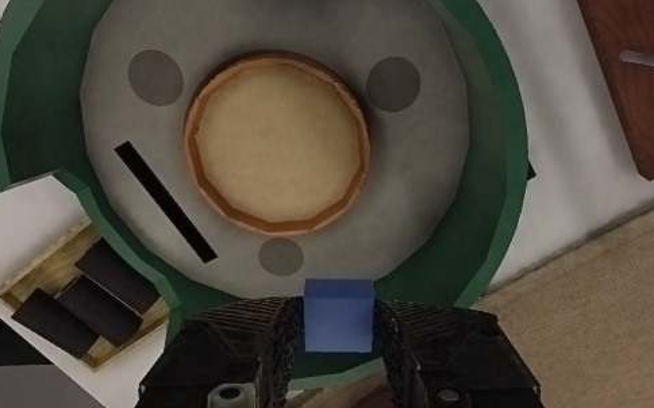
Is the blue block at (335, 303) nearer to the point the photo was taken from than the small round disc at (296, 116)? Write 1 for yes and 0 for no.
1
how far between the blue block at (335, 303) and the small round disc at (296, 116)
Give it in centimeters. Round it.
8
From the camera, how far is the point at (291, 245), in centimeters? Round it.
23
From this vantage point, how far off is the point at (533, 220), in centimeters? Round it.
28
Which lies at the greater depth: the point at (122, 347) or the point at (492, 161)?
point at (122, 347)
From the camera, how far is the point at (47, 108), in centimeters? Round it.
18
